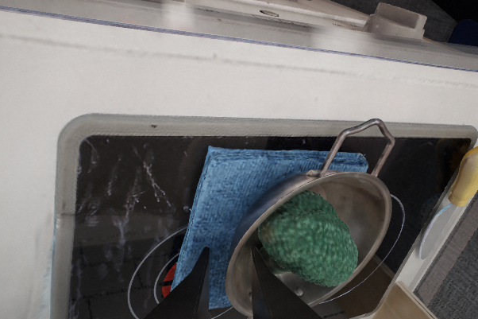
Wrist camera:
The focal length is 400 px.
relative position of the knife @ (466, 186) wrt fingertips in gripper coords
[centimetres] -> right: 17.2cm, up: 1.4cm, forward: 8.6cm
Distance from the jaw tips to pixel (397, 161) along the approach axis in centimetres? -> roughly 6.1cm
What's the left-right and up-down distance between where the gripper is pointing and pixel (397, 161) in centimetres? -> right: 11.0cm, up: 3.7cm
